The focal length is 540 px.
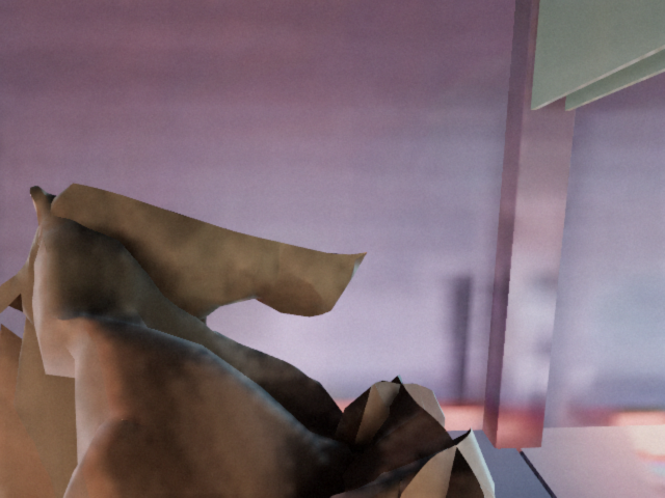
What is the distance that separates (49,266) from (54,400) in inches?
1.78

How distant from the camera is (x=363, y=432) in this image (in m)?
0.074

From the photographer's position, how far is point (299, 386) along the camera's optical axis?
11.5 cm

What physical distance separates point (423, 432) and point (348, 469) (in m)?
0.010

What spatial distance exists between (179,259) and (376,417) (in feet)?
0.157

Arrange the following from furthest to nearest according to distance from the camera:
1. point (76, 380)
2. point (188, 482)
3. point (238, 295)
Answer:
point (238, 295) > point (76, 380) > point (188, 482)

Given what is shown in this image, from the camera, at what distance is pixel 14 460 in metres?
0.122

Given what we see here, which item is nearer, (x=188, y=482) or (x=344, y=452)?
(x=188, y=482)

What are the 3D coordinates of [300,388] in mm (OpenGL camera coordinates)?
(-7, -30, -114)

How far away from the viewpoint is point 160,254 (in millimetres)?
100

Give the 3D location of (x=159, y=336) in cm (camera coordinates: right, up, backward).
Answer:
(-2.2, -1.1, -6.9)

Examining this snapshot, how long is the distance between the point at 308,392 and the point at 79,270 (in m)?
0.053

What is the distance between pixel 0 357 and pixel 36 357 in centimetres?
1.6

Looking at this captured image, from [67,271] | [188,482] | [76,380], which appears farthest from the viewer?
[67,271]

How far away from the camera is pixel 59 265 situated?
8.7cm

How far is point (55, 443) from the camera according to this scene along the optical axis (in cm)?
11.8

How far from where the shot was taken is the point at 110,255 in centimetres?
9.3

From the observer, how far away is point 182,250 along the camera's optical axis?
10.1 centimetres

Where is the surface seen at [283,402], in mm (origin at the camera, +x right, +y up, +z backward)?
(-9, -29, -104)

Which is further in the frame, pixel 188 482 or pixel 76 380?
pixel 76 380

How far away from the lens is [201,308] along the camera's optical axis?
0.106 m

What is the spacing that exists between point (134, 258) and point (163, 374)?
5.0cm

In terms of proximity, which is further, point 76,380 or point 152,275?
point 152,275
